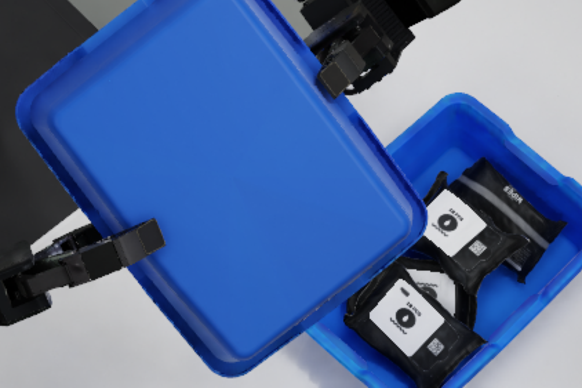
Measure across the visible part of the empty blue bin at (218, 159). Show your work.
True span ≈ 31.3 cm
Opposite edges: (110, 20), (334, 307)
Span in the image = √((334 - 110)² + (307 - 20)²) = 364 px
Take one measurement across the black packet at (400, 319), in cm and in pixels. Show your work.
True span ≈ 12.4 cm
Opposite edges: (365, 288), (455, 367)
Span in the image = √((455 - 365)² + (367 - 288)²) = 120 px
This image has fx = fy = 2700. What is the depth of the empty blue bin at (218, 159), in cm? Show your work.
Distance from the camera = focal length × true span / span in the image = 2700 × 31.3 / 364 = 232.2 cm
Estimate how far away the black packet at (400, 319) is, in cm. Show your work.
Distance from the camera = focal length × true span / span in the image = 2700 × 12.4 / 120 = 279.0 cm
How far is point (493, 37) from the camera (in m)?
3.016
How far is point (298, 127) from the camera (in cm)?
229.0
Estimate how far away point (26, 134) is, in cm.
233.3
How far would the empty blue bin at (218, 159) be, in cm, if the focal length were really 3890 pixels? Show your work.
Distance from the camera = focal length × true span / span in the image = 3890 × 31.3 / 364 = 334.5 cm
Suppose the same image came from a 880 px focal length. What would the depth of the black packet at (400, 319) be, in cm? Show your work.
Distance from the camera = focal length × true span / span in the image = 880 × 12.4 / 120 = 90.9 cm
